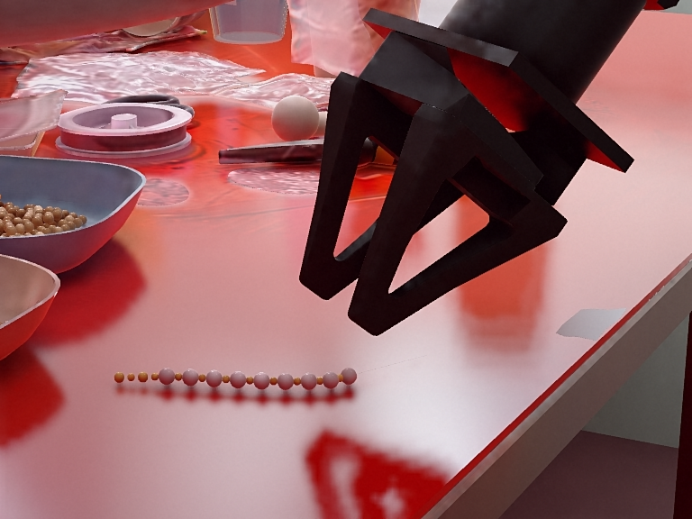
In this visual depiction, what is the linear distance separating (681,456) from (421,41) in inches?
37.67

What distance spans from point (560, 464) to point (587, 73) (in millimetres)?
1746

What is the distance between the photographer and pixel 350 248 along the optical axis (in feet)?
1.941

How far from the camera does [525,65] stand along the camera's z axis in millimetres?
519

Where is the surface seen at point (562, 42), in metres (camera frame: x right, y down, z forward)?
(0.075, -0.075, 0.551)

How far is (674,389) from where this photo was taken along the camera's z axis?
229.3 cm

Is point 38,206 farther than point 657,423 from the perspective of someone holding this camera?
No

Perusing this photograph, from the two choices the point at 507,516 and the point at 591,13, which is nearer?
the point at 591,13

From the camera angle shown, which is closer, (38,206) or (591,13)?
(591,13)

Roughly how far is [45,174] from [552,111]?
334 millimetres

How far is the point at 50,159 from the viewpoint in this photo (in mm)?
787

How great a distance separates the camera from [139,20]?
0.231 metres

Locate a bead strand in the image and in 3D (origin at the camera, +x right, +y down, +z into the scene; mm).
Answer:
(328, 380), at (-6, 43, 569)

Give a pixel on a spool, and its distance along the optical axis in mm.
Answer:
(111, 141), 894 mm

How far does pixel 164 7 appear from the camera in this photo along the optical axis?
0.742 ft

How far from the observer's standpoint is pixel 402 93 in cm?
55.4

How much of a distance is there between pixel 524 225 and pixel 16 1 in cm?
35.5

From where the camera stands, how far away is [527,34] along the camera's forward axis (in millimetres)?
549

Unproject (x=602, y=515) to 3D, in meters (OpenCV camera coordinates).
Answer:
(0.340, 0.340, 2.106)
